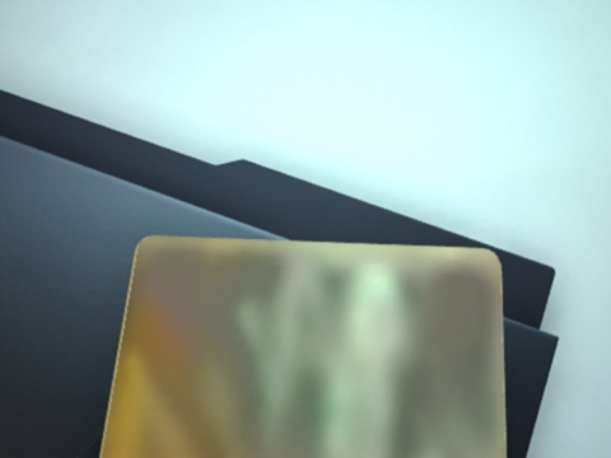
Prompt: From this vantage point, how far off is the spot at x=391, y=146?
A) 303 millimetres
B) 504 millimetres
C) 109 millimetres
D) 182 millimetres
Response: D

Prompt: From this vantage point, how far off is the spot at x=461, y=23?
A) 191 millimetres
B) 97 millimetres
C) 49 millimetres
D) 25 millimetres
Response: A

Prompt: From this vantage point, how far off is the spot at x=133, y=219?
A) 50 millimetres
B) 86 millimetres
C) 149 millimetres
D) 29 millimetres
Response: C

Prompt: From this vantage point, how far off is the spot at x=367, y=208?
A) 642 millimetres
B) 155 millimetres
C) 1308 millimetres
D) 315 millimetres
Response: B

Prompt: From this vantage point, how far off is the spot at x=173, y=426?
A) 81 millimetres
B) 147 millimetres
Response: A

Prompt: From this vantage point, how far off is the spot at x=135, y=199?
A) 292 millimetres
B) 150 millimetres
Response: B

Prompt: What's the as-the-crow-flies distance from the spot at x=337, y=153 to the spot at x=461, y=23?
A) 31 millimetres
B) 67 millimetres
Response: B

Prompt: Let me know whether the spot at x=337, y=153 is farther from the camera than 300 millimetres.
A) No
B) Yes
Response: A

